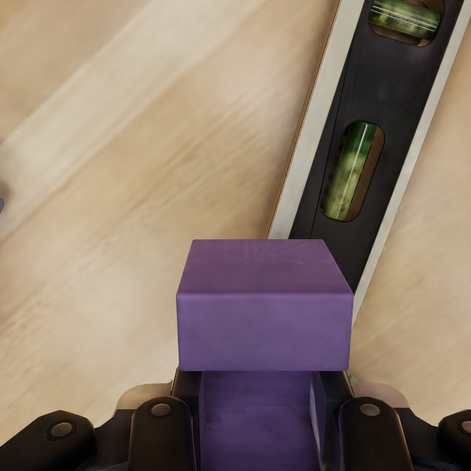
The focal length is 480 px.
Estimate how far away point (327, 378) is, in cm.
11.2
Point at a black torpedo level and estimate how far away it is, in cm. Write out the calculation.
Pixel: (368, 89)
Opposite edges: (297, 122), (414, 166)
Span in the image = sqrt((414 - 297)**2 + (166 - 122)**2) = 125 px
True span ~ 4.4 cm
Distance = focal length * true span / span in the image = 480 * 4.4 / 125 = 16.9 cm
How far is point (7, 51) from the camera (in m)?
0.175
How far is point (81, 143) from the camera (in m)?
0.184
